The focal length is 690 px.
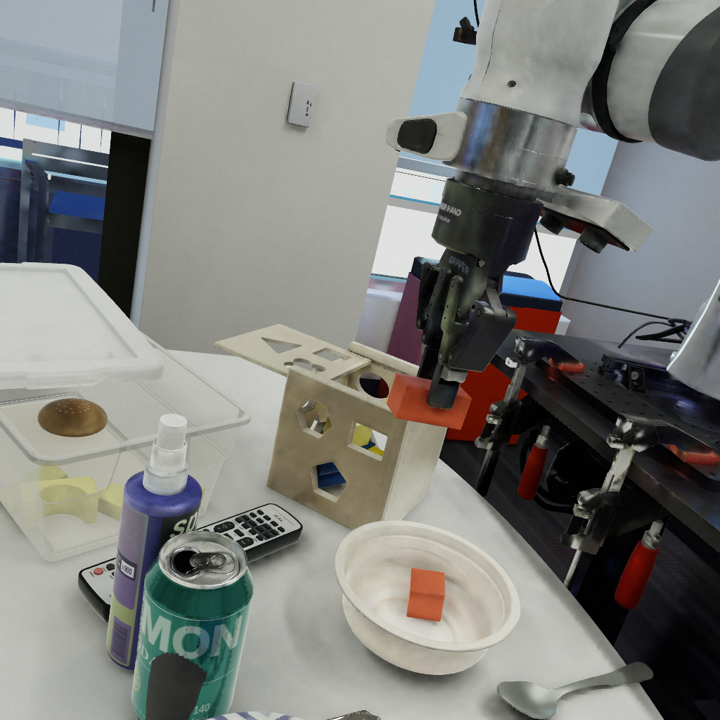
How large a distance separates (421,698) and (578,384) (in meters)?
0.418

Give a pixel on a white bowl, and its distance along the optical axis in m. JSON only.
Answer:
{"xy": [377, 595], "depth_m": 0.603}

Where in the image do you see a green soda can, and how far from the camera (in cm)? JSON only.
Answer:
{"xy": [197, 648], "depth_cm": 41.0}

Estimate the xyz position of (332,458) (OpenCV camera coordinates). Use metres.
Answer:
(-0.027, 0.099, 0.692)

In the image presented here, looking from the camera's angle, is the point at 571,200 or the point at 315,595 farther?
the point at 315,595

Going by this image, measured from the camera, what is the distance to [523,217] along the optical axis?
0.489 m

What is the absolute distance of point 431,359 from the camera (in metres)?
0.573

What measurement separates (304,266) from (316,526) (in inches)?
61.18

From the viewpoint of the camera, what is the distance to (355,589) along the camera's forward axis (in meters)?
0.590

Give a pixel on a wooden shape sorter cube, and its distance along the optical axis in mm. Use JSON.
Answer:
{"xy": [357, 505], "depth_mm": 690}

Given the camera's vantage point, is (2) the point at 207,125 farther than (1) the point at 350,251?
No

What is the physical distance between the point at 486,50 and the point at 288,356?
38.7 cm

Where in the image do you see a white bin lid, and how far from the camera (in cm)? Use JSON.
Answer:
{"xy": [42, 311], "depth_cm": 74.2}

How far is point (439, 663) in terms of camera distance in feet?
1.669

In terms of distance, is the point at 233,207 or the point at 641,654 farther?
the point at 233,207

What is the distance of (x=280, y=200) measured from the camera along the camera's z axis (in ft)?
6.780

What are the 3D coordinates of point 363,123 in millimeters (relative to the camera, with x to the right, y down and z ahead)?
(12, -705, 2052)

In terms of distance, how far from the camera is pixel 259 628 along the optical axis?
0.548 meters

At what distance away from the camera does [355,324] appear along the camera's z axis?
2.309 m

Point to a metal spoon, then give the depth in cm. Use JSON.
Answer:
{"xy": [519, 698], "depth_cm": 53.2}

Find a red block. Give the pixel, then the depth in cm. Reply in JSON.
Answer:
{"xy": [410, 397], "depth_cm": 55.0}

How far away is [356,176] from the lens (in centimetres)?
211.0

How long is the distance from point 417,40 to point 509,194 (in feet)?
5.658
